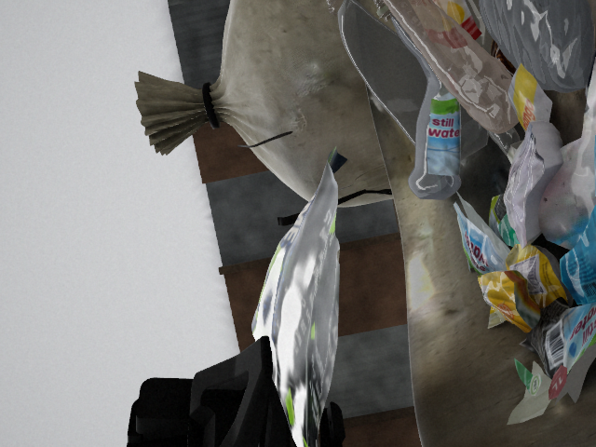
Out of the clear bottle @ (473, 77) and the crumpled whitish scrap @ (527, 193), which one is the farther away?
the clear bottle
Depth reading at point (533, 164) in centimetres?
around 34.4 centimetres
the depth at the yellow juice label @ (513, 300) in centimetres?
around 37.4 centimetres
camera to point (138, 419) longer than camera to point (494, 327)?
no
